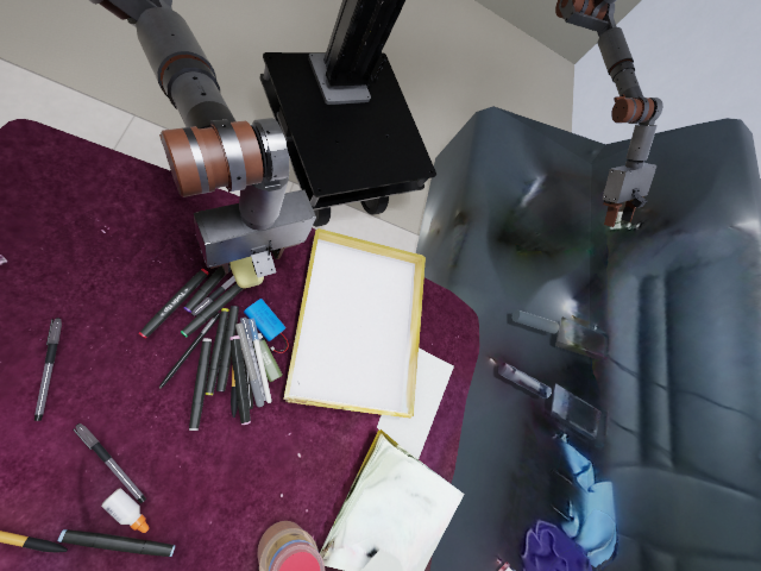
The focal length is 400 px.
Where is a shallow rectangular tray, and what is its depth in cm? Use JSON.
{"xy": [379, 371], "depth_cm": 73.8}
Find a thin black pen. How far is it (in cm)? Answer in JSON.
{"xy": [181, 361], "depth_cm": 61.9}
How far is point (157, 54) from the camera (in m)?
0.402
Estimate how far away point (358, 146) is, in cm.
131.7
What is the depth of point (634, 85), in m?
0.974
